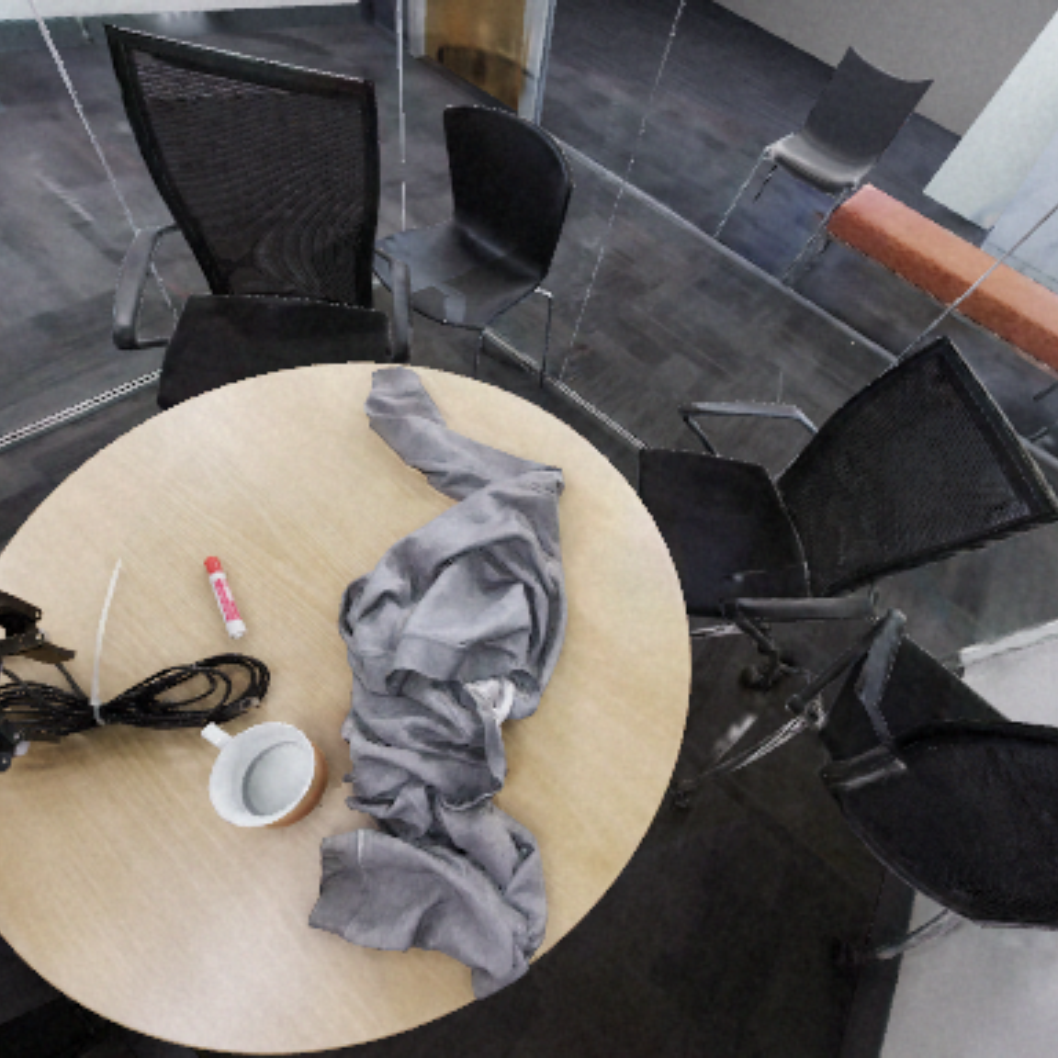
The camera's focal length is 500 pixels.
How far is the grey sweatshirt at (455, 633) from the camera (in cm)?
64.5
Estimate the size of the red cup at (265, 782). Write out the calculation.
Real size ≈ 9.7 cm
Edges: (263, 724), (268, 828)
Apparent size = √((268 − 263)² + (828 − 724)²) = 104 px
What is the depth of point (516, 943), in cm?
49.7
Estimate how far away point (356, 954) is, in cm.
50.8
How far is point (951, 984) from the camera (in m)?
1.070
